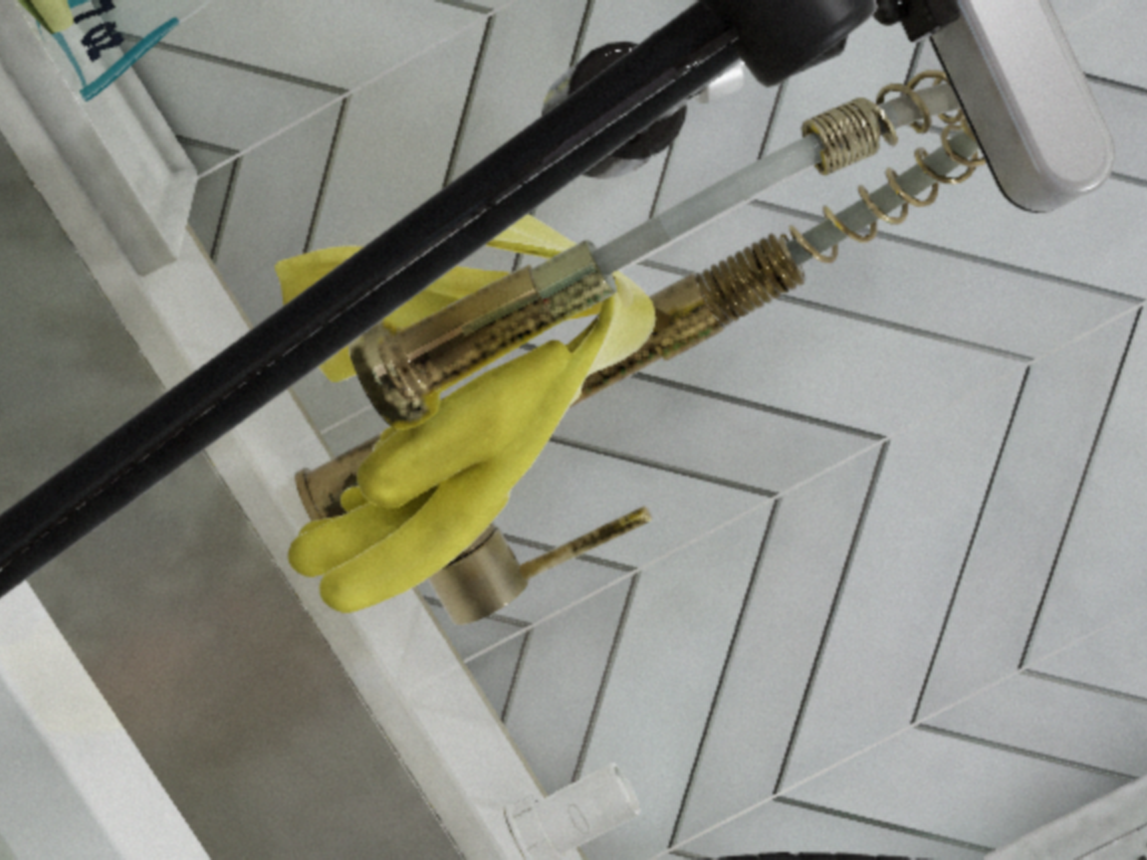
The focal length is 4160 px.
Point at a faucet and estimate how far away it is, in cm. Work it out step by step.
Pixel: (532, 301)
Edges: (366, 396), (593, 243)
Size in the image = √((593 - 366)² + (396 - 243)²) = 274 px
True size ≈ 12.1 cm
Depth = focal length × true size / size in the image = 4160 × 12.1 / 274 = 183.7 cm
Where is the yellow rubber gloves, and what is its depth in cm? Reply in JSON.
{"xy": [462, 452], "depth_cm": 188.1}
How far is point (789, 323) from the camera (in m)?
2.131
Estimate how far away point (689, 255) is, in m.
2.119
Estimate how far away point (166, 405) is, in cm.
119.5
